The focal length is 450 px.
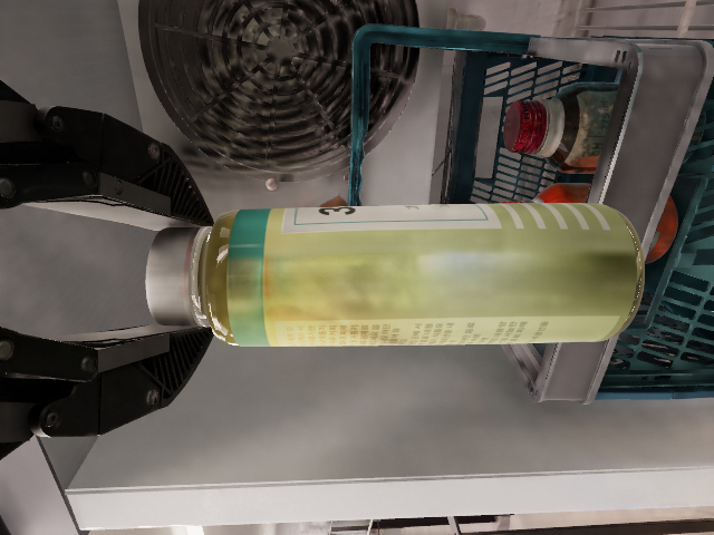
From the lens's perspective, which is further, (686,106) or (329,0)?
(329,0)

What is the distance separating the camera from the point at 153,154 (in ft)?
0.465

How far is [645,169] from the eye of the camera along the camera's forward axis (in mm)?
203

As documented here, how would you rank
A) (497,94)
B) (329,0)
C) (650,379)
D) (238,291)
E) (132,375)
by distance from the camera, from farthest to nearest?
(497,94), (329,0), (650,379), (238,291), (132,375)

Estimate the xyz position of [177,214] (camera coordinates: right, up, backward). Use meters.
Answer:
(-0.063, 0.019, -0.157)

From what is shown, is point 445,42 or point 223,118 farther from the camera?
point 223,118

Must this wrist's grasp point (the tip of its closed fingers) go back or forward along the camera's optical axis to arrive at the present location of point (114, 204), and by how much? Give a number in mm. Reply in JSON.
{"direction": "back", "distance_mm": 61}

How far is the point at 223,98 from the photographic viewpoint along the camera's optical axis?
331 mm

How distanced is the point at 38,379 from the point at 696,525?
140.1 centimetres

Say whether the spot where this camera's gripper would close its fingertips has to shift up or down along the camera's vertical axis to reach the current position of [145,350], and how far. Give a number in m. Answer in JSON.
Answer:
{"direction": "down", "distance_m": 0.022}

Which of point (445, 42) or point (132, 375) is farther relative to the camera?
point (445, 42)

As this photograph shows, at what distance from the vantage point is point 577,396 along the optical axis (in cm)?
27.0

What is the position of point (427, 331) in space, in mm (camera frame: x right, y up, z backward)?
(26, -23, -163)

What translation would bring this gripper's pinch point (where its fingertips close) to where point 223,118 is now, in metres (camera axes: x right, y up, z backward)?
(-0.028, 0.116, -0.148)

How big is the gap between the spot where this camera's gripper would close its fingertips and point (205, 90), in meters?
0.196

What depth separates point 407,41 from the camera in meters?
0.292

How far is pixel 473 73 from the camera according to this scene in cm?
44.6

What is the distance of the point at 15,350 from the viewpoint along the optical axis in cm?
9.0

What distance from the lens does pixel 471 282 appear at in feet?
0.502

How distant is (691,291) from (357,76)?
0.239m

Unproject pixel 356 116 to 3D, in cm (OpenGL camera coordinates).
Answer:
(0.0, 10.7, -31.7)

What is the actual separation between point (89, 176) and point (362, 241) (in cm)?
8.2

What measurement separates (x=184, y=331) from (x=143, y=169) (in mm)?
59

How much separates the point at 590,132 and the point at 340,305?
0.253 metres

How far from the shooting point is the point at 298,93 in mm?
331

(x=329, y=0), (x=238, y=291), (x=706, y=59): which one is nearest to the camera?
(x=238, y=291)
